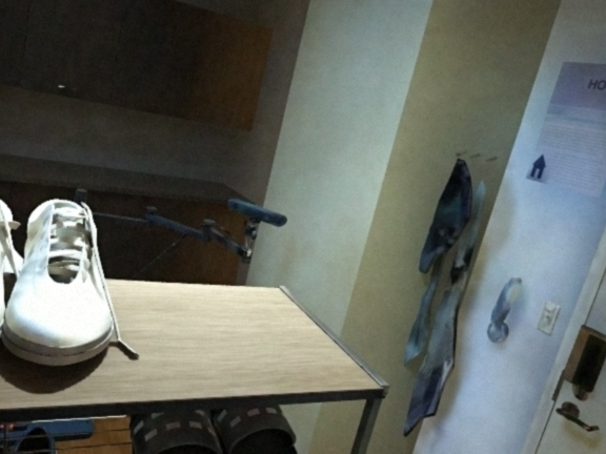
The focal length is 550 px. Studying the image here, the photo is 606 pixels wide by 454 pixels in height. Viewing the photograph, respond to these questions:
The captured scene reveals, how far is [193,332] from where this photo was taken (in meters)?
0.689

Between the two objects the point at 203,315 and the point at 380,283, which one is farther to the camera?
the point at 380,283

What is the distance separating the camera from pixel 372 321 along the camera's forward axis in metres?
2.169

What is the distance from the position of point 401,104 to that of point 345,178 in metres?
0.370

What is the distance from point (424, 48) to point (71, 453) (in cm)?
219.3

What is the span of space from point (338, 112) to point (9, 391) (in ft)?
6.228

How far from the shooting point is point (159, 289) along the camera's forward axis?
791 millimetres

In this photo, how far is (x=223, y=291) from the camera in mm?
847

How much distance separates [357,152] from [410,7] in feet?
1.753

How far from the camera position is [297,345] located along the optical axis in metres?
0.733

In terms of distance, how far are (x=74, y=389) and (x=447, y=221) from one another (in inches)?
69.20

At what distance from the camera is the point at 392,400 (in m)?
2.381

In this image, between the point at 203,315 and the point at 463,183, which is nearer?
the point at 203,315

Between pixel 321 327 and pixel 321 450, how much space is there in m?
1.635

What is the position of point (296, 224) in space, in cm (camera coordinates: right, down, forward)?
(-3.1, -1.2, 243.0)

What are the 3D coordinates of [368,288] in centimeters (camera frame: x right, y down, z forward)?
(24.7, 23.2, 210.3)

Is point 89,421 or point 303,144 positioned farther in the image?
point 303,144

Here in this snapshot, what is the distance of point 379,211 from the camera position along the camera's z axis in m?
2.011

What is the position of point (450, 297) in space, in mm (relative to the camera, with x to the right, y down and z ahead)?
(601, 290, 2294)

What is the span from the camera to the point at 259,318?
783 millimetres

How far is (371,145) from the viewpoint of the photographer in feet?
6.700

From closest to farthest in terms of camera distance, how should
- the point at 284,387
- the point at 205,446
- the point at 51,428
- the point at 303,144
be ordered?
1. the point at 284,387
2. the point at 205,446
3. the point at 51,428
4. the point at 303,144

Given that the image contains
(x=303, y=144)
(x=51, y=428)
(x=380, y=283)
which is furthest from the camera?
(x=303, y=144)
